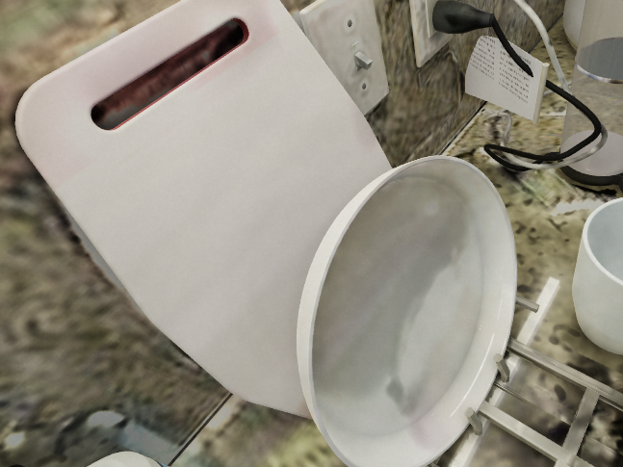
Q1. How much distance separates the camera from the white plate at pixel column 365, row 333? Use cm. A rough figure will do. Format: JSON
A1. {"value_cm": 27}

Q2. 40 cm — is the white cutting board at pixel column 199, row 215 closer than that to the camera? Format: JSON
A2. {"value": true}

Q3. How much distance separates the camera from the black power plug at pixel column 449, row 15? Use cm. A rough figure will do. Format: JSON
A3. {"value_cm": 40}

